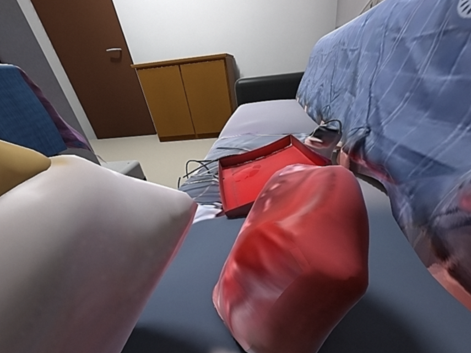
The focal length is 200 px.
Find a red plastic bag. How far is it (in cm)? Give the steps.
Pixel: (272, 286)
Endpoints: (239, 232), (364, 294)
Apparent span = √((364 − 239)² + (294 − 232)²) = 140 px
Actual span ≈ 9.6 cm
Distance = focal length × actual span / apparent span = 200 × 9.6 / 140 = 13.7 cm
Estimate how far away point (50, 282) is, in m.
0.06
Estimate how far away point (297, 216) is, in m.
0.14
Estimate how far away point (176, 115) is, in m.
2.24
